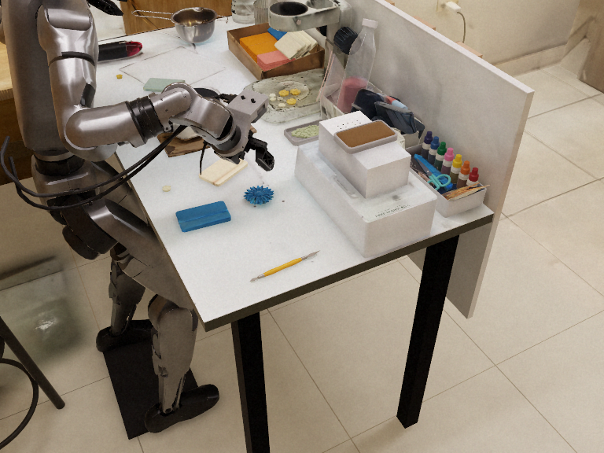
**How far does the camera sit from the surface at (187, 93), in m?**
0.89

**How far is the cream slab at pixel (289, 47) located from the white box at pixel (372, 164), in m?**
0.67

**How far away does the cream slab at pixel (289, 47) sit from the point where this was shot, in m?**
1.52

